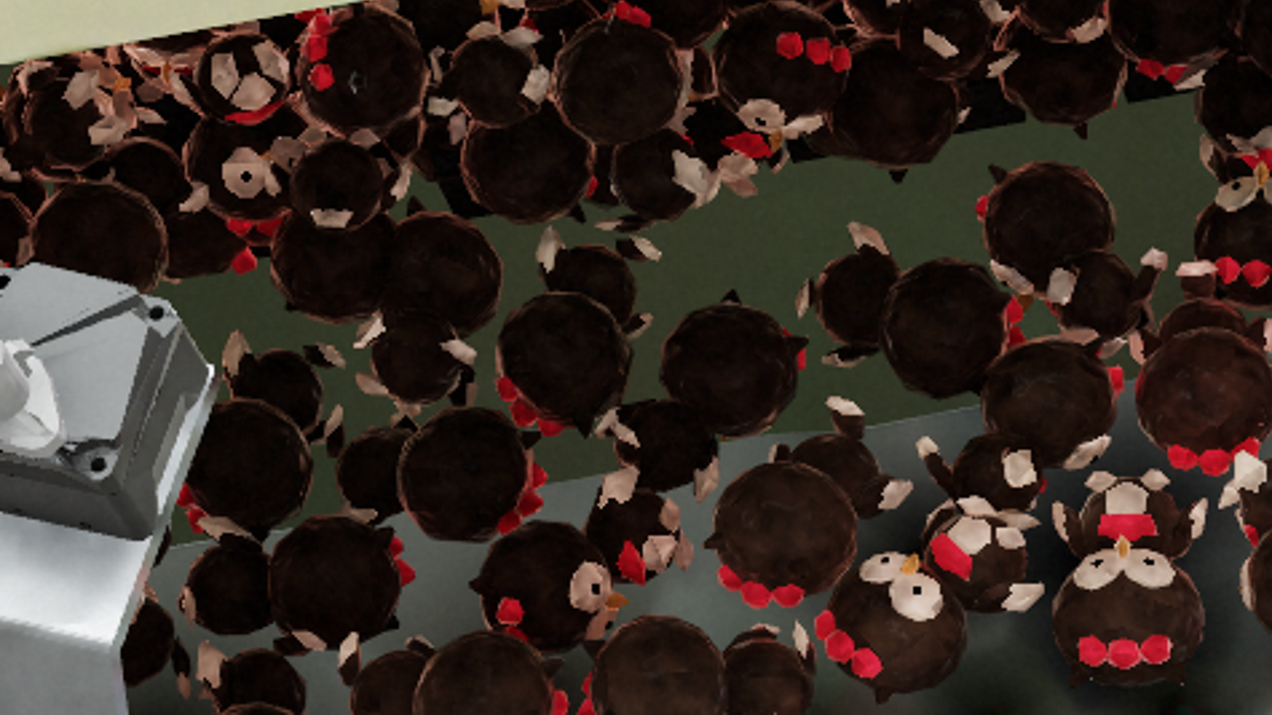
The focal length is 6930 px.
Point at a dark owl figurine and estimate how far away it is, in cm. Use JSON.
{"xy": [555, 338], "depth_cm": 115.0}
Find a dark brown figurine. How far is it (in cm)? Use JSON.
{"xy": [1206, 352], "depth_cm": 112.5}
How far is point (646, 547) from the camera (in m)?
1.124
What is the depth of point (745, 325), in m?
1.143
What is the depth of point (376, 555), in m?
1.125
